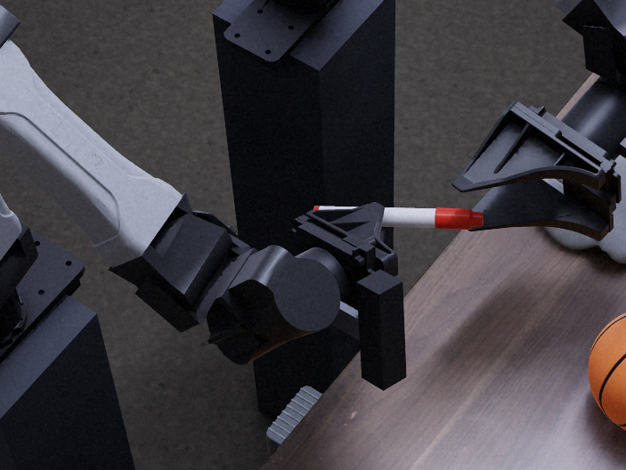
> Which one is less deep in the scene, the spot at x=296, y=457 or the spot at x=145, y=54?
the spot at x=296, y=457
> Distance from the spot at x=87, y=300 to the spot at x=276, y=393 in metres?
0.4 meters
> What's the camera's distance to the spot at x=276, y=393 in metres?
2.5 meters
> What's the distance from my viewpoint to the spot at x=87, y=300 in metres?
2.7 meters
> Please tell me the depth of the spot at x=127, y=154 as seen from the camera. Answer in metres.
2.9 meters
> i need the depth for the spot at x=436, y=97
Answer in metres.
2.9 meters
